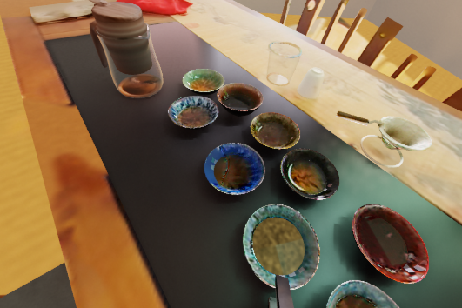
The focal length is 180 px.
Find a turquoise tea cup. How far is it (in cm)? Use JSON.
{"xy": [272, 250], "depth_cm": 20.0}
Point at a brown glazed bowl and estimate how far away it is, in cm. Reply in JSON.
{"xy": [247, 99], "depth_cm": 34.9}
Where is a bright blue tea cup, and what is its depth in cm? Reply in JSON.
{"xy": [232, 170], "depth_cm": 25.7}
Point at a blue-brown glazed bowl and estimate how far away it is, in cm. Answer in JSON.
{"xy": [195, 106], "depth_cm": 33.0}
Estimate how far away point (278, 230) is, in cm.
21.3
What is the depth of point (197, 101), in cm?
33.2
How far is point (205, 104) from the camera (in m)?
0.33
